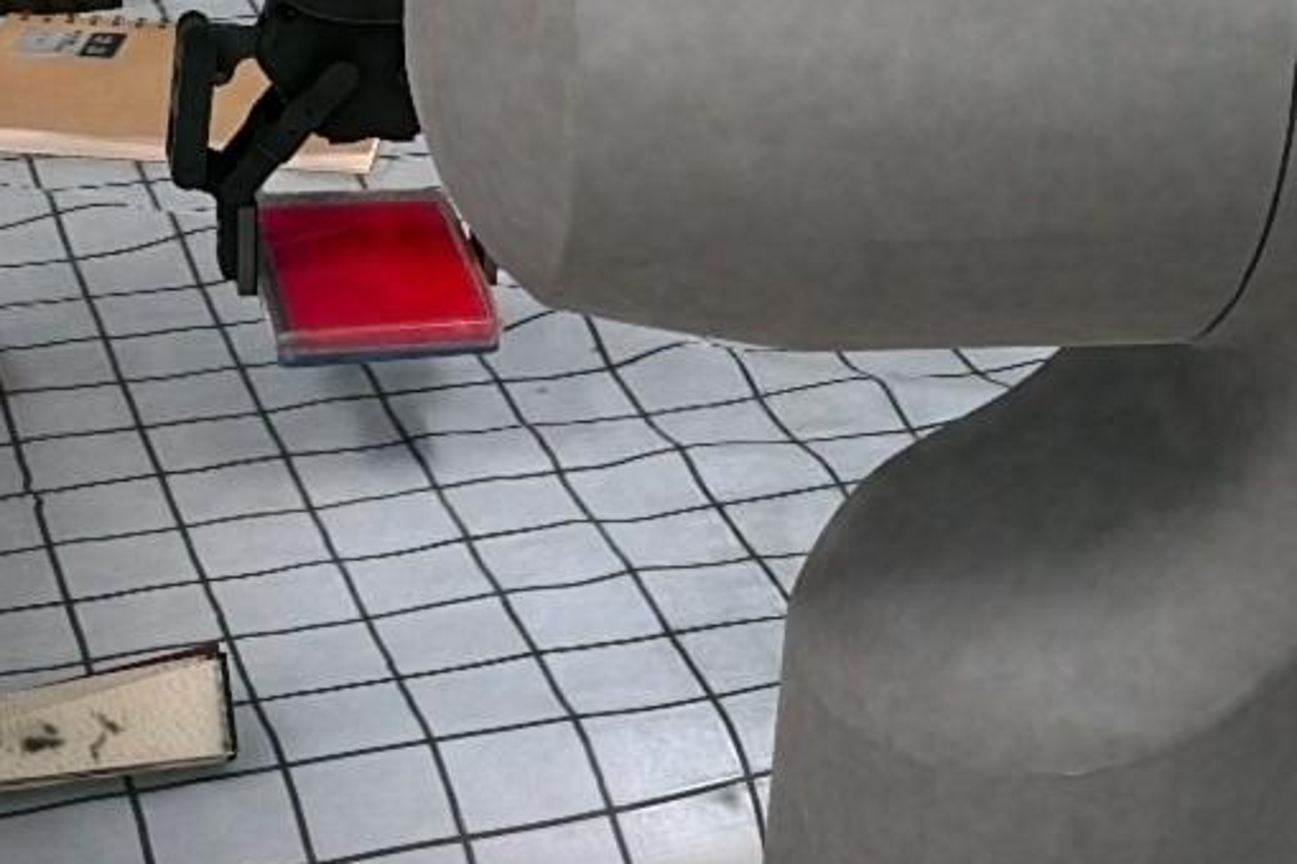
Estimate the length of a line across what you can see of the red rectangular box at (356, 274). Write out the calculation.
Actual size ≈ 8.4 cm
Edges: (257, 282), (481, 266)
Apparent size = √((481 − 257)² + (282 − 266)²) = 225 px
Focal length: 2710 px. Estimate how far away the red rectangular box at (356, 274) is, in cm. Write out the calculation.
Depth = focal length × actual size / apparent size = 2710 × 8.4 / 225 = 101.2 cm
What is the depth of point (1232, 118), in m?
0.41
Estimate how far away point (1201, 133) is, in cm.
40.6
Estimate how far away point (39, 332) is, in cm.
110.6
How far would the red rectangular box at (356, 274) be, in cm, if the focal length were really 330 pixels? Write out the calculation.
Depth = focal length × actual size / apparent size = 330 × 8.4 / 225 = 12.3 cm
